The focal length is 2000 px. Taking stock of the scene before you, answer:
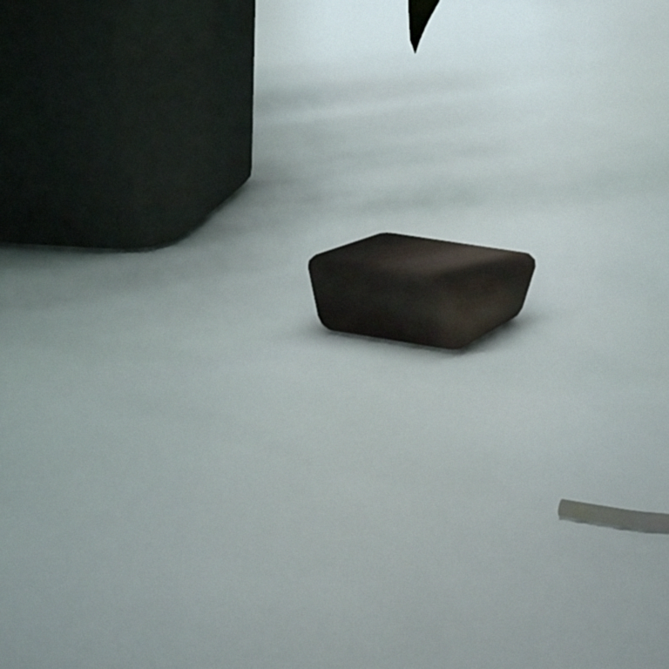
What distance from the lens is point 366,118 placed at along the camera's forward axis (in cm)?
97.1

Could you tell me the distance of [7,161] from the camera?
773mm

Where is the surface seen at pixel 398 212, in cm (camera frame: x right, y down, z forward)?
(2.6, -5.0, 81.5)

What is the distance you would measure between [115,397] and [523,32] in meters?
0.594

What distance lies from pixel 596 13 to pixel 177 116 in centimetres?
50.8

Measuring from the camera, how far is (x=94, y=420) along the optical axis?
2.005ft

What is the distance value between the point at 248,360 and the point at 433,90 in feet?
1.313

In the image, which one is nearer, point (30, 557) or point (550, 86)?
point (30, 557)

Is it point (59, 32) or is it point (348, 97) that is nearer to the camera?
point (59, 32)

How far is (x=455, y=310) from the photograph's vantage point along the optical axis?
0.649m

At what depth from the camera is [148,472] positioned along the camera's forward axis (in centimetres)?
57.2

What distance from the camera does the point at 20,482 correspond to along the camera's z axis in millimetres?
568

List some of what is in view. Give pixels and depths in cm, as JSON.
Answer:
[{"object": "small dark brown block", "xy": [417, 273], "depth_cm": 65.2}]

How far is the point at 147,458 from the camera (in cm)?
58.2

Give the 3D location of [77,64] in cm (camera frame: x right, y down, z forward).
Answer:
(-9.7, -10.2, 75.0)

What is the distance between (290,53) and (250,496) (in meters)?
0.604

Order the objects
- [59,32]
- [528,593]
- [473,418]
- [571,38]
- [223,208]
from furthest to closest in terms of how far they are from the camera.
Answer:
[571,38]
[223,208]
[59,32]
[473,418]
[528,593]

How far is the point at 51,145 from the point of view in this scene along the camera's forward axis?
765mm
